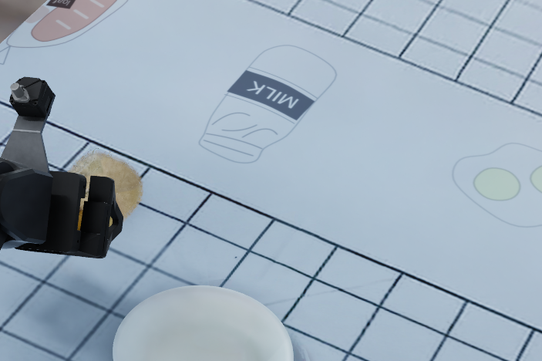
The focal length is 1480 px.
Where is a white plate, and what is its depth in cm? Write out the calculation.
Pixel: (217, 342)
Edge pixels: (112, 354), (293, 354)
Apparent span = 293 − 112 = 181 px
True span ≈ 15.7 cm
Depth = focal length × true span / apparent span = 1480 × 15.7 / 181 = 128.4 cm
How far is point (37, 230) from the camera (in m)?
1.169
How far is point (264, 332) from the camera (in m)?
1.332
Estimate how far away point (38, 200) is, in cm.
116.6
